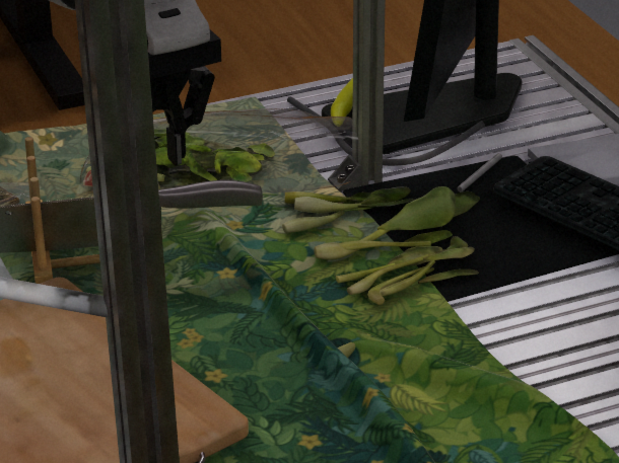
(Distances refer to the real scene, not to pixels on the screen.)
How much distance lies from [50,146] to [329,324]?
51.7 centimetres

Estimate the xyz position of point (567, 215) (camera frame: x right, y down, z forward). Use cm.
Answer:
(29.0, -1.8, 213.9)

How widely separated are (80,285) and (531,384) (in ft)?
1.665

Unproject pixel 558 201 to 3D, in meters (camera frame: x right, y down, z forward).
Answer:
(0.283, -0.035, 2.165)

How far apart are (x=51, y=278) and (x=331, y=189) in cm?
36.7

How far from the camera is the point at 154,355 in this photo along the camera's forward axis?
1084 millimetres

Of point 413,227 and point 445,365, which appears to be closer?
point 445,365

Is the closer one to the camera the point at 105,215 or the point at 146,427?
the point at 105,215

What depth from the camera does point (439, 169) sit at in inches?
89.86

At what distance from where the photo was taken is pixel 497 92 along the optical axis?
241.8 centimetres

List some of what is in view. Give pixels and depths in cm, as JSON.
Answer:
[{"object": "black keyboard", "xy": [599, 208], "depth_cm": 215.3}, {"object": "wooden rack", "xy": [45, 265], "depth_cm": 206.7}, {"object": "small pakchoi", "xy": [411, 252], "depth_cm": 210.9}]

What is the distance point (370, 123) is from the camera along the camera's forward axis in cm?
222.1

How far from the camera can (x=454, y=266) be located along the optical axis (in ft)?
6.881

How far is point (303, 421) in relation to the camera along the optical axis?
186.6 cm

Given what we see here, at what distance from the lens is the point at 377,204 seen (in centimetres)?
218.9

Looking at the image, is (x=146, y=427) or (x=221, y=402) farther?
(x=221, y=402)

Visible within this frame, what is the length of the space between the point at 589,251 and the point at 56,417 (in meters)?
0.639

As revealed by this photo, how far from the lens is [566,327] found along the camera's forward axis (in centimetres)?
201.6
